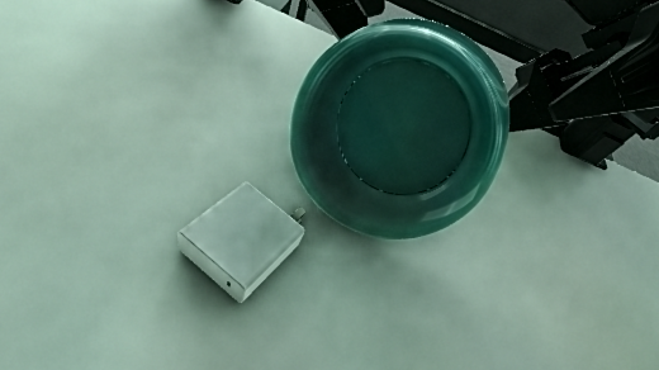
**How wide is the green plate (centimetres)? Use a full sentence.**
Width-wise, the green plate comes in at 16.9 centimetres.

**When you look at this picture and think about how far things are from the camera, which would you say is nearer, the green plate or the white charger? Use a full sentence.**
Checking the green plate against the white charger, the one with less depth is the white charger.

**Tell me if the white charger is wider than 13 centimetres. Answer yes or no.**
No

